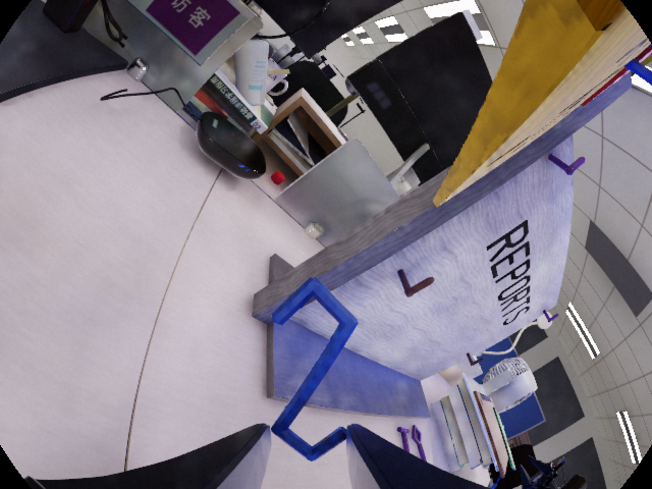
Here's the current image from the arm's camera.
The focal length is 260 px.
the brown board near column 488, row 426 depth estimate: 33.2 cm.
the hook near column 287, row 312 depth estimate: 8.1 cm.
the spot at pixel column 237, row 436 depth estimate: 6.0 cm.
